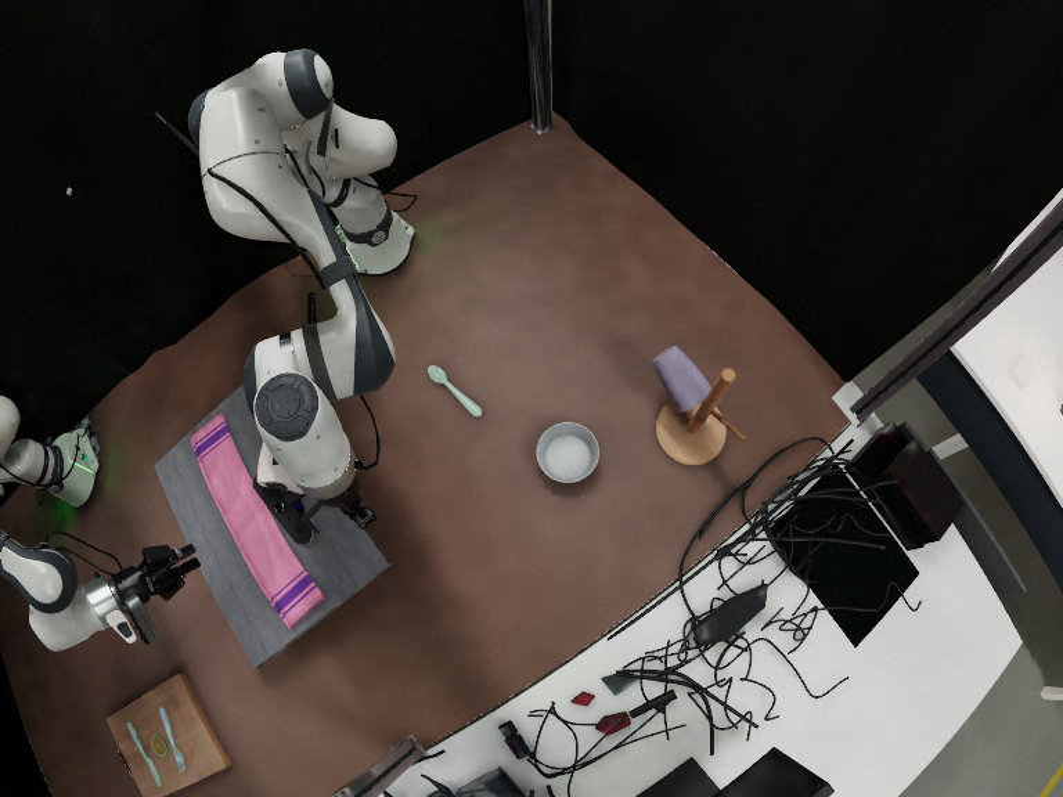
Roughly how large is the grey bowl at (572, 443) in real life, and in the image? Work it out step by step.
Physical span ≈ 11.9 cm
Edges: (537, 452), (599, 452)
Span in the image = 599 - 537 = 62 px
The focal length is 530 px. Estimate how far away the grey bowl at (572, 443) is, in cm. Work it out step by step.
Depth = focal length · physical span / span in the image = 530 · 11.9 / 62 = 101.7 cm
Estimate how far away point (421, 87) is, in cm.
112.2
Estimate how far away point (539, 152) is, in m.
1.345
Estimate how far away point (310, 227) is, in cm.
55.2
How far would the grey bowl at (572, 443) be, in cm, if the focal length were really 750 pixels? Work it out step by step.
Depth = focal length · physical span / span in the image = 750 · 11.9 / 62 = 144.0 cm
